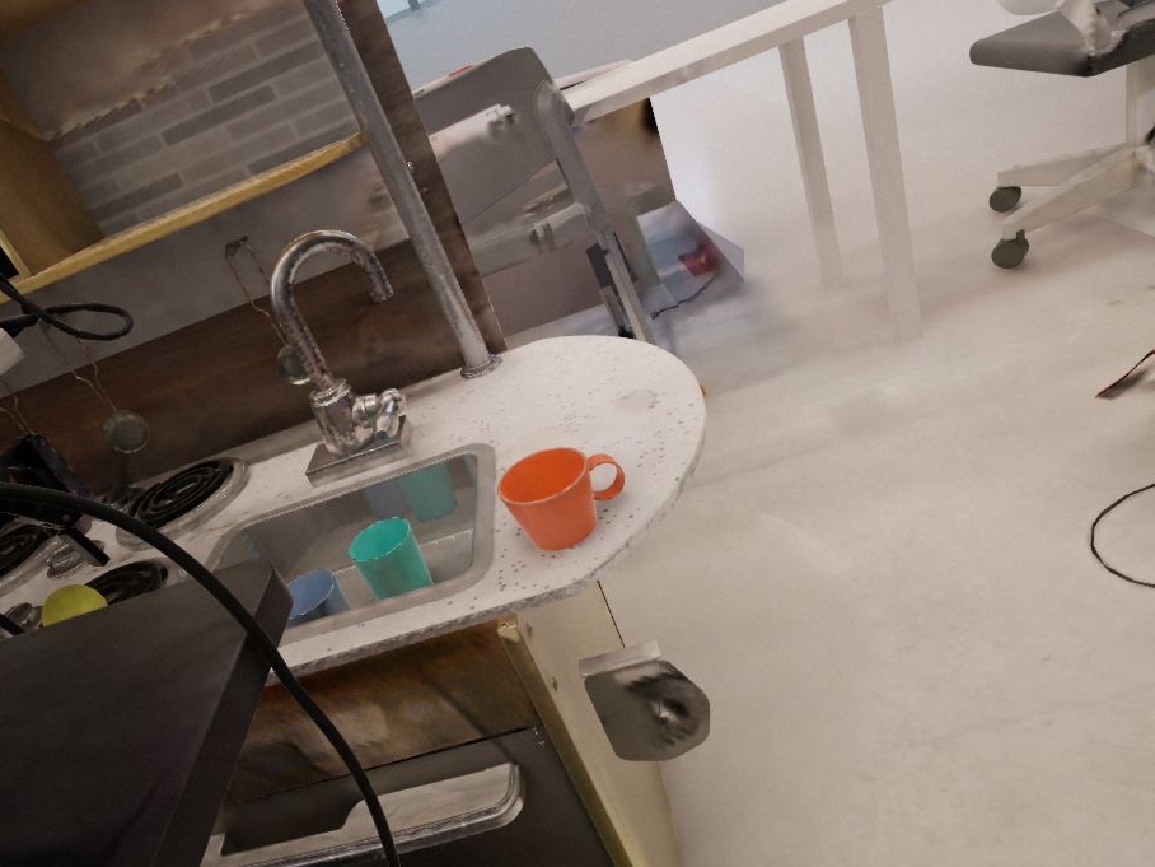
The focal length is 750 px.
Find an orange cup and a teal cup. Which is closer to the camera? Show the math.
Orange cup: at (543, 479), depth ≈ 48.9 cm
Teal cup: at (373, 548), depth ≈ 57.5 cm
Compare the depths: 48.9 < 57.5
Answer: orange cup
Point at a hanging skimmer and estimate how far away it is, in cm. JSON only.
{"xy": [131, 437], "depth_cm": 75.6}
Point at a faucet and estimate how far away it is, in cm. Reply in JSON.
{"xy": [368, 260], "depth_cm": 63.3}
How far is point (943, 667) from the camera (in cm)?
92.2
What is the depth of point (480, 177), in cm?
136.2
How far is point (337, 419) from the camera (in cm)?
63.7
